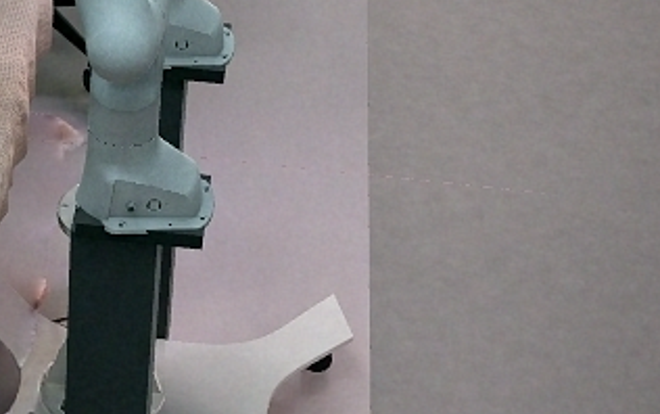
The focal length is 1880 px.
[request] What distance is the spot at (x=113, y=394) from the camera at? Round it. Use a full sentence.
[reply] Looking through the camera, the spot at (x=113, y=394) is about 319 cm away.
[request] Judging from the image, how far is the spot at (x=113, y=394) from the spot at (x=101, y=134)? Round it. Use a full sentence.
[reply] The vector from the spot at (x=113, y=394) to the spot at (x=101, y=134) has a length of 51 cm.
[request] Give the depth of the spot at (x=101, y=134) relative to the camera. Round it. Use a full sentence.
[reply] Along the camera's viewing axis, the spot at (x=101, y=134) is 291 cm out.
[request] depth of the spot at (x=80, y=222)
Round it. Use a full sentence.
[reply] From the viewpoint of this photo, the spot at (x=80, y=222) is 297 cm away.
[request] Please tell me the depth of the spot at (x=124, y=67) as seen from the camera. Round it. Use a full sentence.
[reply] The camera's distance to the spot at (x=124, y=67) comes out to 275 cm.
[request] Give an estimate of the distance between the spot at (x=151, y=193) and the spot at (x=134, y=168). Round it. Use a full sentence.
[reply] In the real scene, the spot at (x=151, y=193) and the spot at (x=134, y=168) are separated by 5 cm, point to point.
